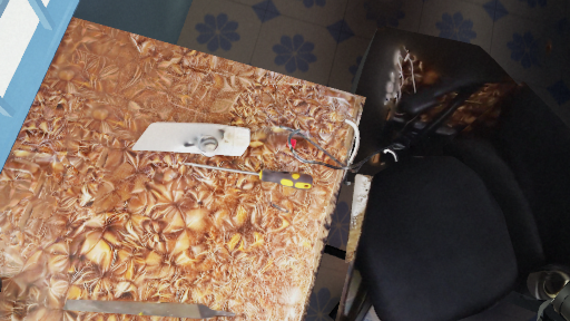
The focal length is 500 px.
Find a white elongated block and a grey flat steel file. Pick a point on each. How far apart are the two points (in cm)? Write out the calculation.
White elongated block: at (177, 140), depth ≈ 96.4 cm
Grey flat steel file: at (150, 309), depth ≈ 88.7 cm
Gap in the image plane ≈ 30.2 cm
Depth gap = 96.4 - 88.7 = 7.7 cm
Total distance = √(gap in the image plane² + depth gap²) = √(30.2² + 7.7²) = 31.2 cm
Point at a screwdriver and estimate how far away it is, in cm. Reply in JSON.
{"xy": [288, 177], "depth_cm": 96.3}
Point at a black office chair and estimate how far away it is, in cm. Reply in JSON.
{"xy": [451, 222], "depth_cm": 136.5}
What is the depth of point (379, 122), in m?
1.590
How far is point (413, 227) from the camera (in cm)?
134.9
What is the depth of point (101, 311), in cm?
87.7
